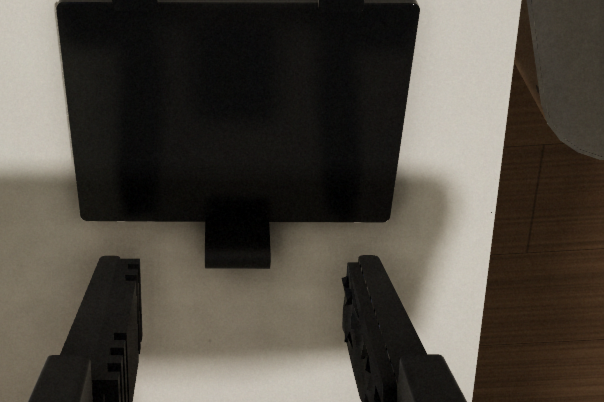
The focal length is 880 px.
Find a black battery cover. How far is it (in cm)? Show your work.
Position in the image: (315, 129)
Endpoints: (70, 129), (403, 129)
Apparent span = 403 - 70 = 333 px
Physical span ~ 6.0 cm
Depth = focal length * physical span / apparent span = 880 * 6.0 / 333 = 15.9 cm
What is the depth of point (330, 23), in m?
0.146
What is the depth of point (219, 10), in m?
0.145
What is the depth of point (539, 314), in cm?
124.9
